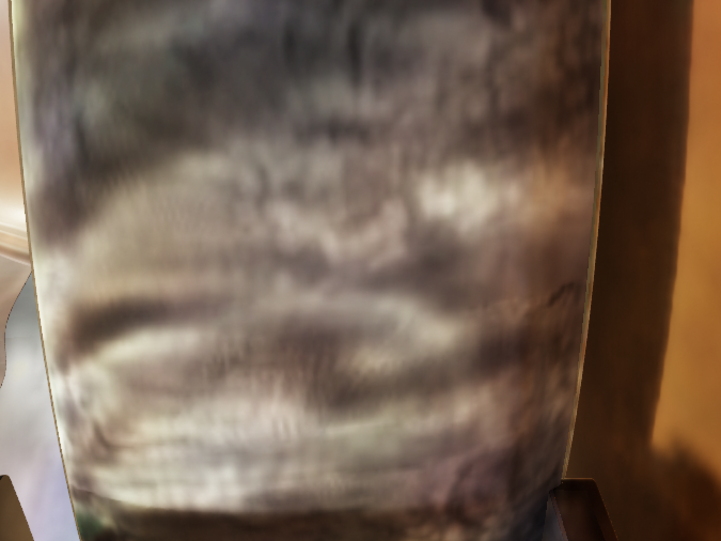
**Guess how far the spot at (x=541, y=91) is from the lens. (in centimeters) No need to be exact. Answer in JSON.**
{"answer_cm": 7}

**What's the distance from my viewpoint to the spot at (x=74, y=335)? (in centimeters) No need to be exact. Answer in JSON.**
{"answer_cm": 8}

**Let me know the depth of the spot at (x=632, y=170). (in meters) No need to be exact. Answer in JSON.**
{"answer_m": 0.09}

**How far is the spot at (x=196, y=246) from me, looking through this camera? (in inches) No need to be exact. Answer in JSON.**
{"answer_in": 3}

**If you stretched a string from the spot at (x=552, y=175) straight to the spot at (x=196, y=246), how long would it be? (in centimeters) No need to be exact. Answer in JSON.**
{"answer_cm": 4}

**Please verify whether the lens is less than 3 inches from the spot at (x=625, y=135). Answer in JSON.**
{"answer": false}

